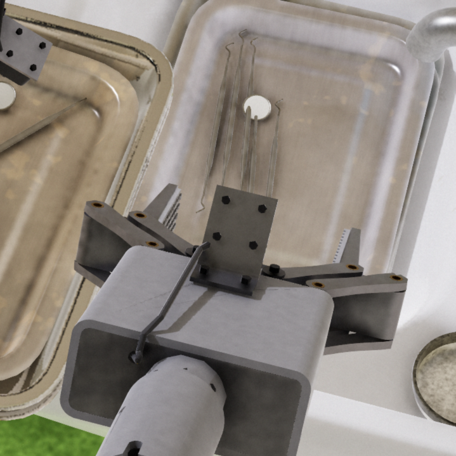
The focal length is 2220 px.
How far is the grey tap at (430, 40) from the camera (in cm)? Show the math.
Real size ≈ 3.5 cm
Endpoints: (430, 12), (430, 62)
Size in pixels = 62 - 12 = 50 px
Depth = focal length × real size / size in pixels = 2220 × 3.5 / 50 = 155.4 cm
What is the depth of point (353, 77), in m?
1.653
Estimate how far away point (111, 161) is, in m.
1.380
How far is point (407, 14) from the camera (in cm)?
170.7
